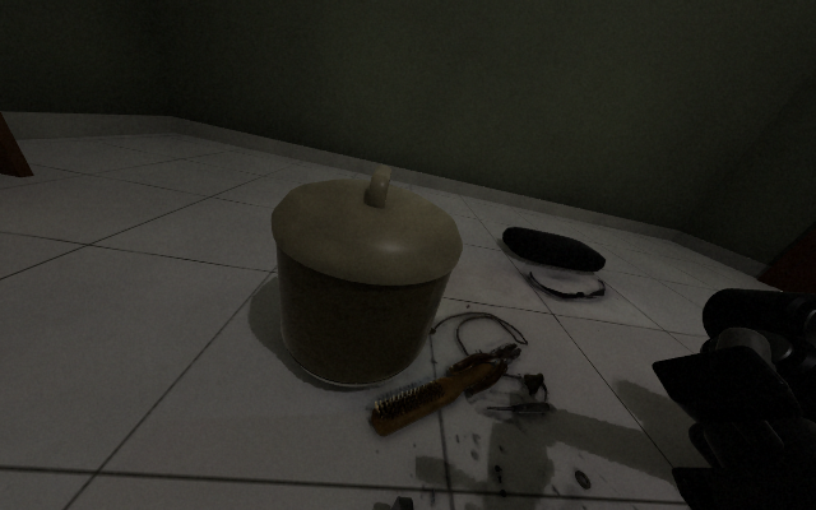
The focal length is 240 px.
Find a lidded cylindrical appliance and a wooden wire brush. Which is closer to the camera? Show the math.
Lidded cylindrical appliance: pixel (367, 240), depth ≈ 25.8 cm
Wooden wire brush: pixel (422, 406), depth ≈ 37.8 cm
Depths: 25.8 < 37.8
Closer: lidded cylindrical appliance
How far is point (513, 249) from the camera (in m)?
1.006
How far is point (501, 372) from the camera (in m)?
0.456
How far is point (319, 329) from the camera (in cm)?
30.9
